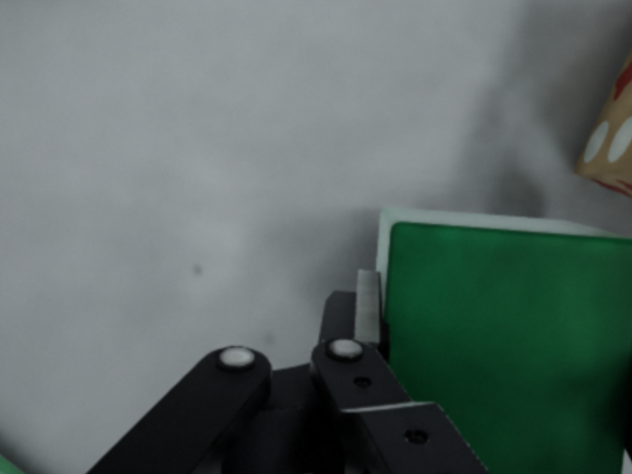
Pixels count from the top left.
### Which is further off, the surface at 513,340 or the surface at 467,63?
surface at 467,63

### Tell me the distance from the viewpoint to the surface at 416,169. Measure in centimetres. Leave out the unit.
18.9

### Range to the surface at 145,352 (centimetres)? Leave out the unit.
19.8

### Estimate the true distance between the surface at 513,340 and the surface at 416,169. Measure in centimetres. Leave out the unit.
6.8

